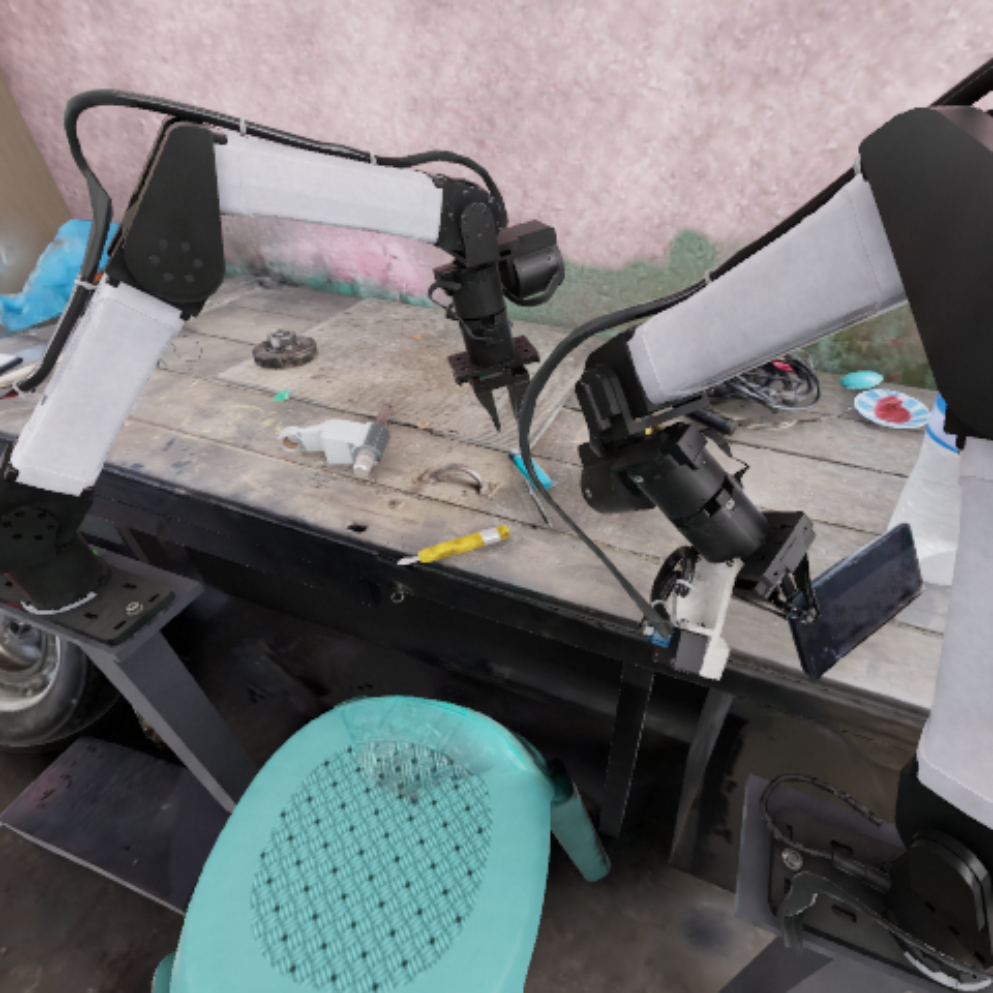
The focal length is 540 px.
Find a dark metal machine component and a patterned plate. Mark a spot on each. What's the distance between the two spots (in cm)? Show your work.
Dark metal machine component: pixel (278, 348), depth ≈ 95.1 cm
Patterned plate: pixel (880, 404), depth ≈ 88.4 cm
Difference in the image plane ≈ 102.2 cm
Depth difference = 95.1 - 88.4 = 6.7 cm
Distance = sqrt(difference in the image plane^2 + depth difference^2) = sqrt(102.2^2 + 6.7^2) = 102.4 cm
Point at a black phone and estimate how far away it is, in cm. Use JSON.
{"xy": [876, 582], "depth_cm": 48.9}
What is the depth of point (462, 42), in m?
0.879
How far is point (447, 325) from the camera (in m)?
1.106
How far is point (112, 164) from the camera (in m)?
1.256
